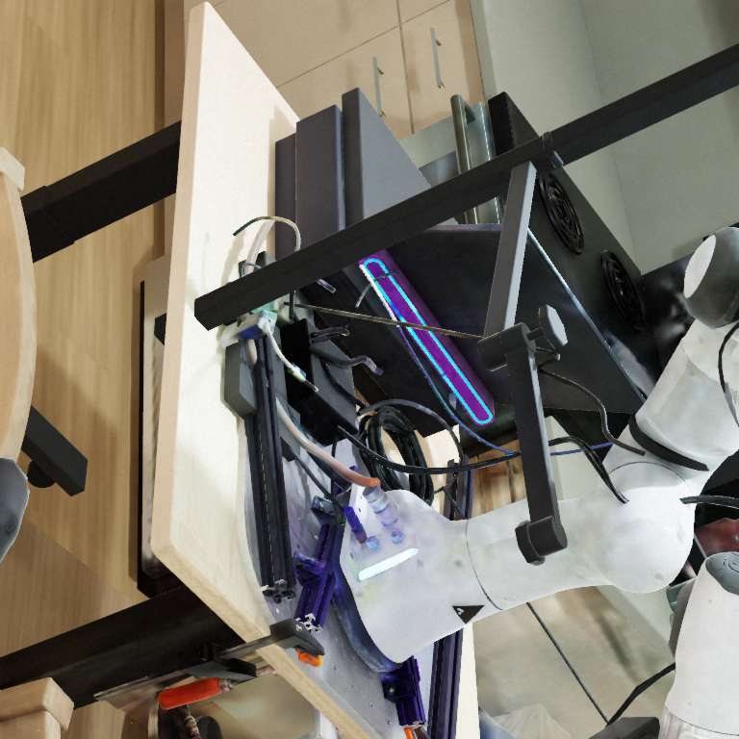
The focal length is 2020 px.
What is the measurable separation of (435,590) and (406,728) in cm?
20.3

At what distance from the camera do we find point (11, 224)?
6.338 ft

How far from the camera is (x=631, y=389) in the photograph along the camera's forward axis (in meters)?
2.553

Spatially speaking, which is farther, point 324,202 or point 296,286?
point 324,202

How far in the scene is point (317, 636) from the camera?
2.243 meters

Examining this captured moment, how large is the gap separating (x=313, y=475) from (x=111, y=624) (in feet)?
0.938

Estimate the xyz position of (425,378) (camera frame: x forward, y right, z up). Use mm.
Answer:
(2618, 73, -12)

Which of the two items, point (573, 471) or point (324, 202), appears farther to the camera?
point (573, 471)

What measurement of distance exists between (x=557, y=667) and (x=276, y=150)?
121.4cm

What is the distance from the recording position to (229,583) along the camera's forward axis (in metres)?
2.128

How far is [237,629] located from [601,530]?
40.2cm

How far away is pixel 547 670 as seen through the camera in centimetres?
350.6

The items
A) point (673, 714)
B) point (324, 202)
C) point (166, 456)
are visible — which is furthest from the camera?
point (324, 202)

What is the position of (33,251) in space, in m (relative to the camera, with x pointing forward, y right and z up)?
(2.992, -0.499, 0.175)

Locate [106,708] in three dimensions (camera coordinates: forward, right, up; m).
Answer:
(3.401, -0.444, -0.572)

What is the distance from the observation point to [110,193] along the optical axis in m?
2.918

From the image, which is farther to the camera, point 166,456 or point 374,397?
point 374,397

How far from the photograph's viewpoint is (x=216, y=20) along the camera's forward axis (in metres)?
2.719

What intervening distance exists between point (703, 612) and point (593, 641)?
1831mm

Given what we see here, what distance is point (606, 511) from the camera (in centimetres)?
213.9

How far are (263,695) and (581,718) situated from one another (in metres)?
0.585

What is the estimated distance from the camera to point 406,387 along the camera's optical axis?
262.9 cm

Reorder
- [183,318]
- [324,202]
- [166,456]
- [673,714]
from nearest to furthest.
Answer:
[673,714]
[166,456]
[183,318]
[324,202]
